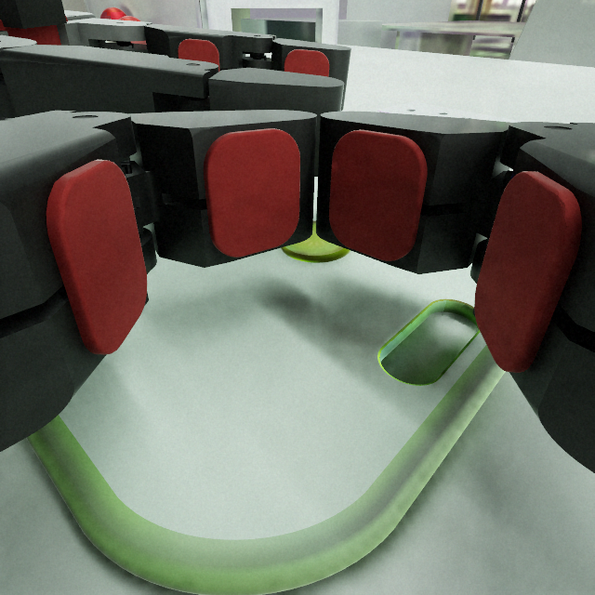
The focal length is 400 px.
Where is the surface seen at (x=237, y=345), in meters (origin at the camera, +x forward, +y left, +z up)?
(0.128, 0.019, -0.015)

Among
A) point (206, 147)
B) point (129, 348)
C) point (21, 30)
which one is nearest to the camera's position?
point (206, 147)

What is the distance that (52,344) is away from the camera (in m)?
0.064

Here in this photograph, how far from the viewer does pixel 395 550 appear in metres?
0.086

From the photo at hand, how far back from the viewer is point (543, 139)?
0.081 m

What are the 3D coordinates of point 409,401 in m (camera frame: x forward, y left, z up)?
(0.110, -0.031, -0.028)

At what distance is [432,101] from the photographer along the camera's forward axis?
0.478 metres

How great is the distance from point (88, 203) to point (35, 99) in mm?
149

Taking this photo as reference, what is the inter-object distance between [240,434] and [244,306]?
0.053 m

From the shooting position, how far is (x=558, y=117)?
41.4cm

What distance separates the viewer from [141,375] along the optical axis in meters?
0.117

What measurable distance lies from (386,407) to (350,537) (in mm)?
35

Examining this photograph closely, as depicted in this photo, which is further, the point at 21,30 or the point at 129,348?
the point at 21,30

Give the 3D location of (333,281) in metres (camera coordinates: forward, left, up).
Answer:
(0.157, -0.014, 0.006)

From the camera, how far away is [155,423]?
0.104m

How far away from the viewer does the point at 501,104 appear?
467 millimetres

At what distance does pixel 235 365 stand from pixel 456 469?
0.066 metres

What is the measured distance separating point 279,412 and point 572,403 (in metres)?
0.067

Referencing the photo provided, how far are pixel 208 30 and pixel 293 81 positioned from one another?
0.160m

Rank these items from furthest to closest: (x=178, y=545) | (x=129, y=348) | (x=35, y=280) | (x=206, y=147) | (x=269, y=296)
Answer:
(x=269, y=296) > (x=129, y=348) > (x=206, y=147) > (x=178, y=545) > (x=35, y=280)

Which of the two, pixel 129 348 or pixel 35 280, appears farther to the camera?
pixel 129 348

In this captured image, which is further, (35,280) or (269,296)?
(269,296)

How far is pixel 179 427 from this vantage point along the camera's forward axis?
0.338ft
